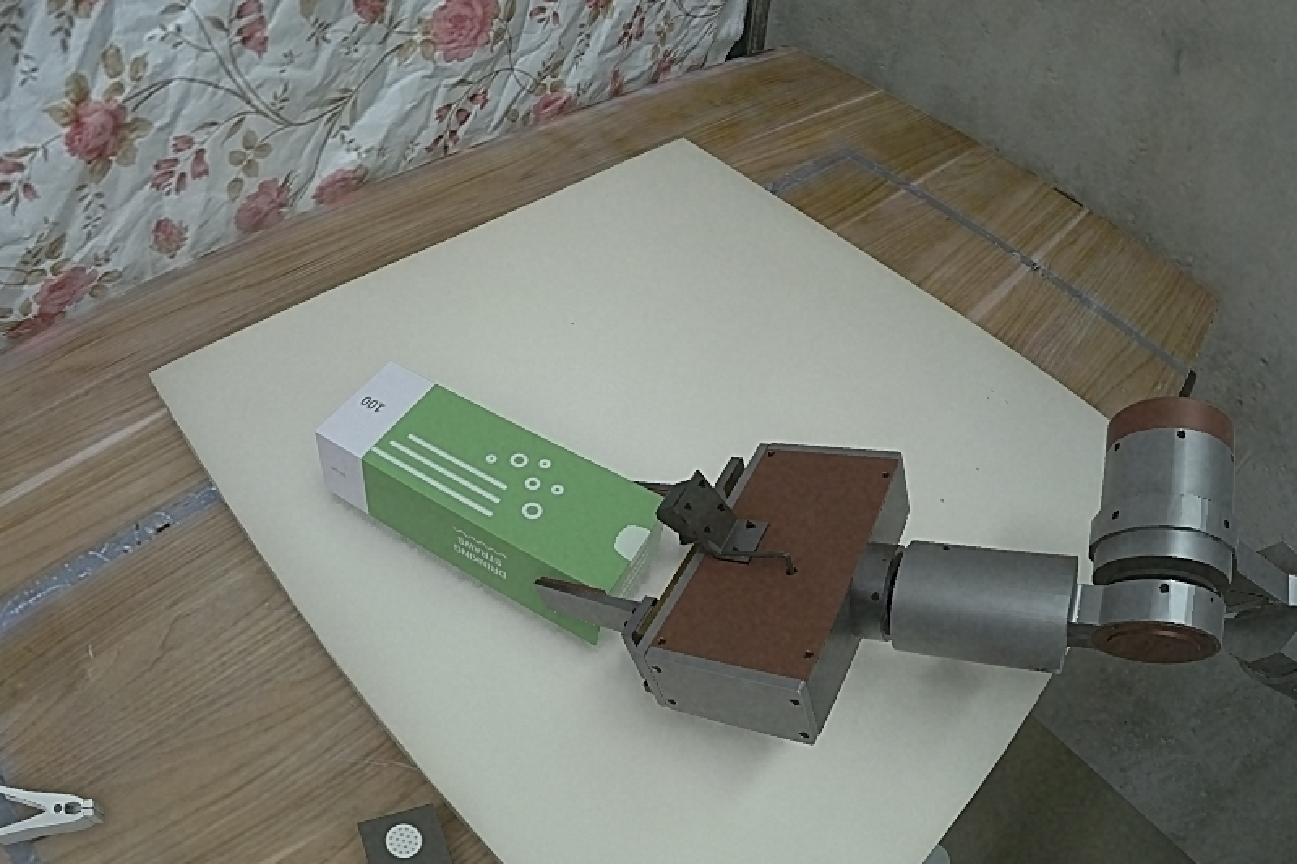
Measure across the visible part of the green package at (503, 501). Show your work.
Actual span ≈ 20.9 cm
Edges: (337, 409), (640, 577)
Apparent span = √((640 - 337)² + (577 - 409)²) = 346 px
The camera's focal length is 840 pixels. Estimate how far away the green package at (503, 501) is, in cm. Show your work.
Depth = focal length × actual span / apparent span = 840 × 20.9 / 346 = 50.7 cm
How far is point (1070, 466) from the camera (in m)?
0.602
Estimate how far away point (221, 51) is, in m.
0.623
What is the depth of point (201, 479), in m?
0.570
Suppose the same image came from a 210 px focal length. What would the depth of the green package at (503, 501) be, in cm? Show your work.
Depth = focal length × actual span / apparent span = 210 × 20.9 / 346 = 12.7 cm
